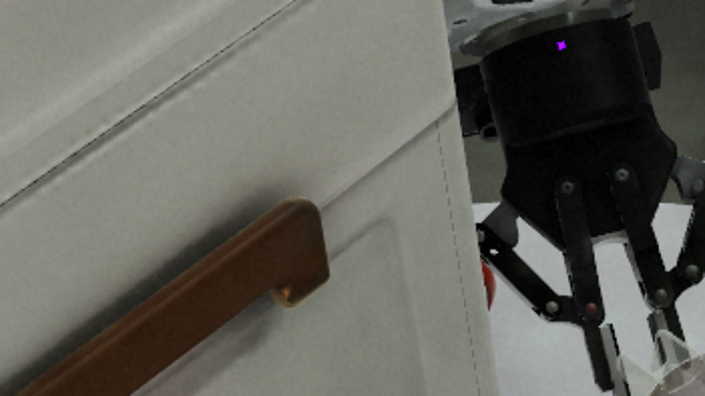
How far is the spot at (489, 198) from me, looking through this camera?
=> about 2.840 metres
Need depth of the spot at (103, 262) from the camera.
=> about 0.577 metres
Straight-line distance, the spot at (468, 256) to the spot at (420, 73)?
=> about 0.071 metres
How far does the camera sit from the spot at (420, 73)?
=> about 0.653 metres
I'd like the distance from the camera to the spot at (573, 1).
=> about 1.055 metres
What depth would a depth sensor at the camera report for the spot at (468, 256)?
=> about 0.697 metres
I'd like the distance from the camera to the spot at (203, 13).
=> about 0.580 metres
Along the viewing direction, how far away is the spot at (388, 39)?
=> about 0.637 metres
